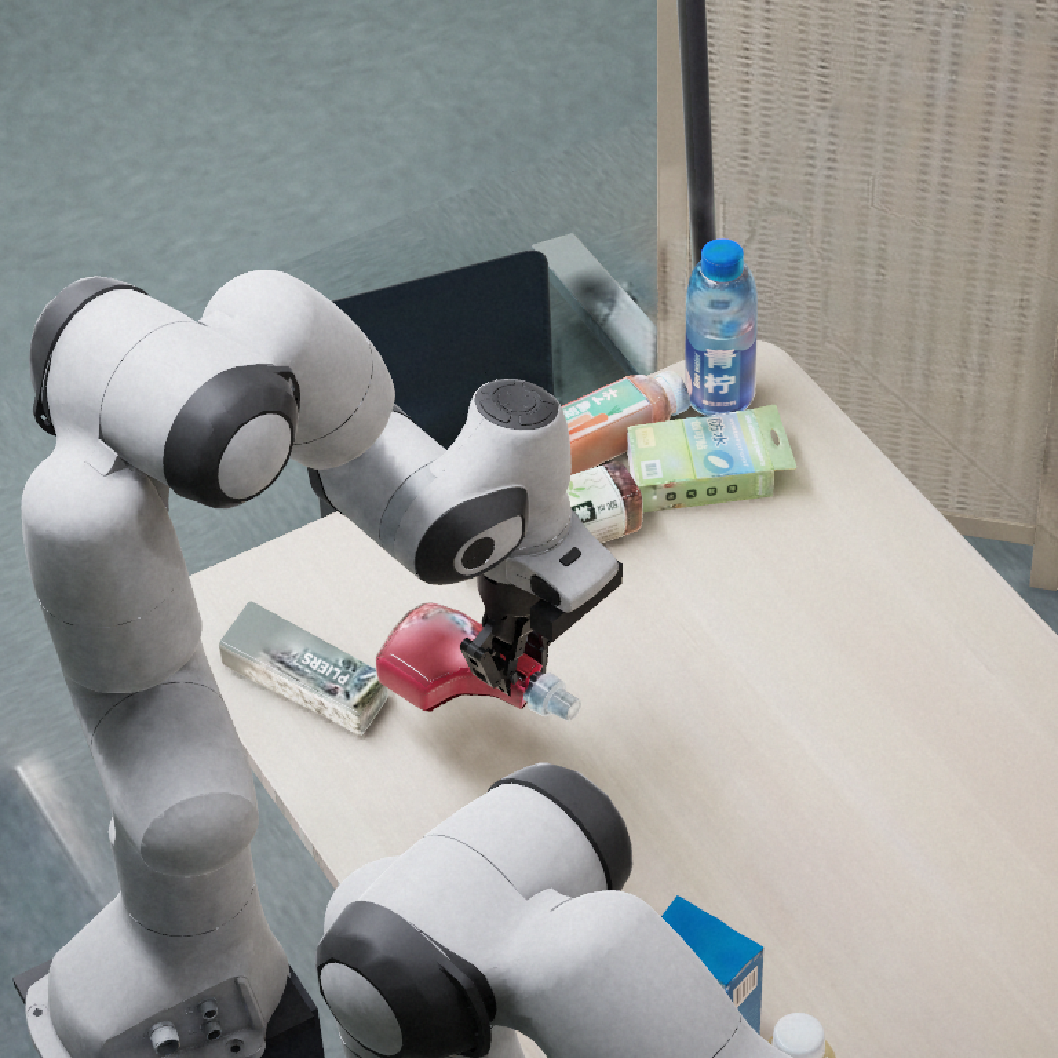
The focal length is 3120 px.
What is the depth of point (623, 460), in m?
3.077
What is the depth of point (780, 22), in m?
3.405
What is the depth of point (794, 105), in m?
3.484
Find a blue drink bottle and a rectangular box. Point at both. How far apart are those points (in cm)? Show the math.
Blue drink bottle: at (715, 306), depth: about 300.2 cm
Rectangular box: at (256, 630), depth: about 289.6 cm
Difference in the image plane: about 53.1 cm
Depth difference = 300.2 - 289.6 = 10.6 cm
Distance = sqrt(difference in the image plane^2 + depth difference^2) = sqrt(53.1^2 + 10.6^2) = 54.1 cm
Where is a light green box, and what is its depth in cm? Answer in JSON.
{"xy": [670, 453], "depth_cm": 302.7}
